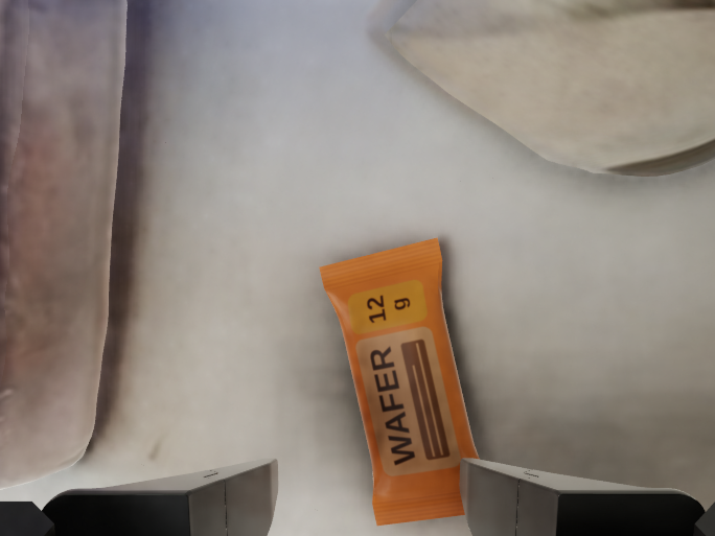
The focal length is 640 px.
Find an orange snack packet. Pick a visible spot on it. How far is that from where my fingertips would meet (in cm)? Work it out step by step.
Where the fingertips would meet: pixel (368, 470), depth: about 19.4 cm
Orange snack packet: pixel (417, 413), depth: about 21.3 cm
Forward = object depth - fingertip depth = 21.3 - 19.4 = 1.9 cm
Right of the fingertips: about 1.7 cm
Down from the fingertips: about -1.4 cm
Straight-line distance = sqrt(forward^2 + right^2 + down^2) = sqrt(1.9^2 + 1.7^2 + (-1.4)^2) = 2.9 cm
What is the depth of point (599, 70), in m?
0.18
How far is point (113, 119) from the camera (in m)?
0.24
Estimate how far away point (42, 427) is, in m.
0.24
